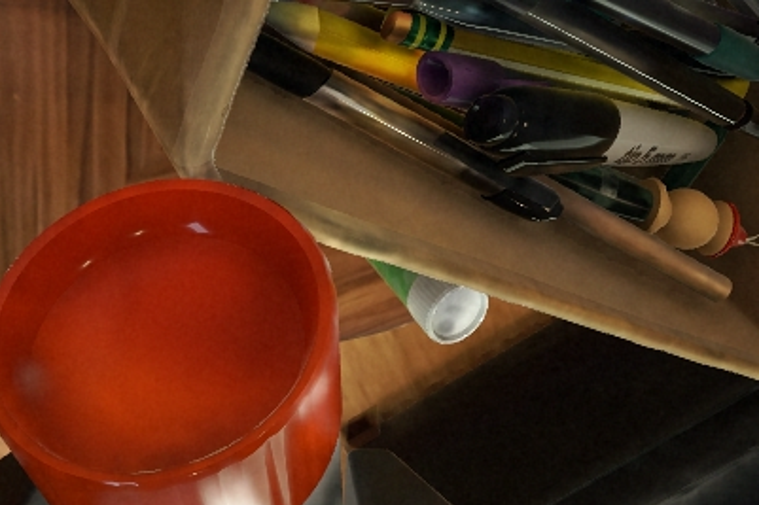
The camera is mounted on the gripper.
Q1. How far forward, along the gripper's axis, is the pen near 398,129 from the tips of the jaws, in inches?
A1. 6.6 inches

Q2. How far forward, along the gripper's axis, is the dark writing utensil near 555,23 from the tips of the jaws, in inches?
A2. 6.9 inches

Q3. Looking at this frame, should the TCP go left to align with the pen near 398,129?
A3. nope

